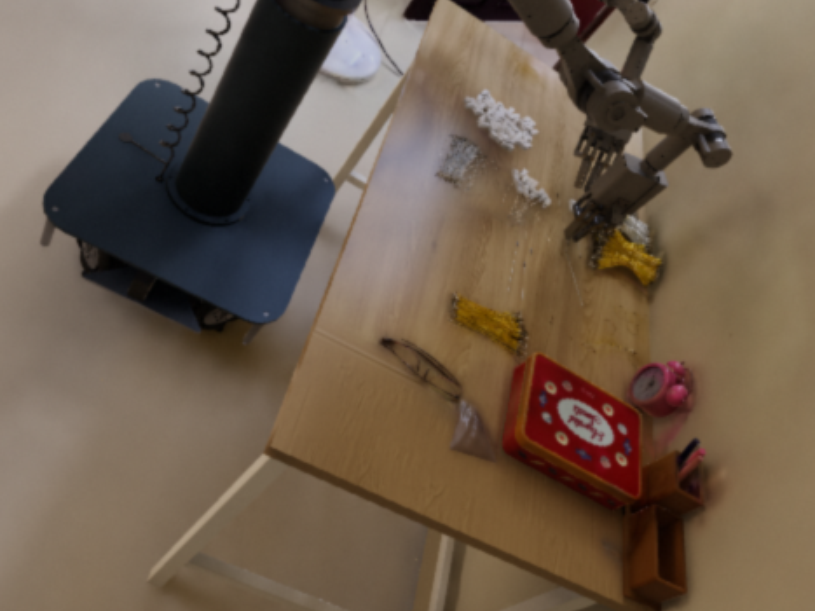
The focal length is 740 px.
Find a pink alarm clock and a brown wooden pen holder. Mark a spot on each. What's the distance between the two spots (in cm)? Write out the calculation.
Pink alarm clock: at (657, 390), depth: about 122.8 cm
Brown wooden pen holder: at (660, 519), depth: about 109.6 cm
Difference in the image plane: about 16.9 cm
Depth difference = 122.8 - 109.6 = 13.2 cm
Straight-line distance = sqrt(difference in the image plane^2 + depth difference^2) = sqrt(16.9^2 + 13.2^2) = 21.4 cm
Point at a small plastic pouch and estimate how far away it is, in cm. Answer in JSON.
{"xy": [466, 435], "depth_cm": 103.4}
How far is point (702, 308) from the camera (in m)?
1.306
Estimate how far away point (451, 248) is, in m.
1.246
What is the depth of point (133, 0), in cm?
225.6
